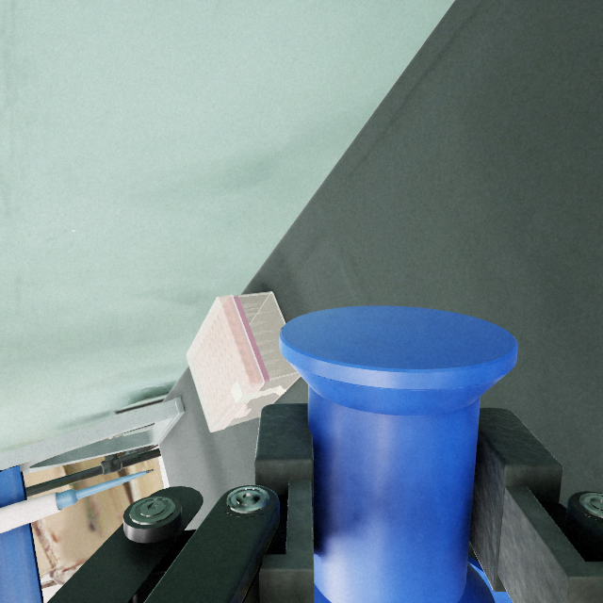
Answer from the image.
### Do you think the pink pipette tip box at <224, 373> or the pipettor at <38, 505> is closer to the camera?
pink pipette tip box

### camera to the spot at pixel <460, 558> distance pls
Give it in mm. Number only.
69

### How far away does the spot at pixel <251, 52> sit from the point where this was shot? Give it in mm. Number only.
591

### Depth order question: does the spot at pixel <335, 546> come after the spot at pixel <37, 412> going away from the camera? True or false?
false

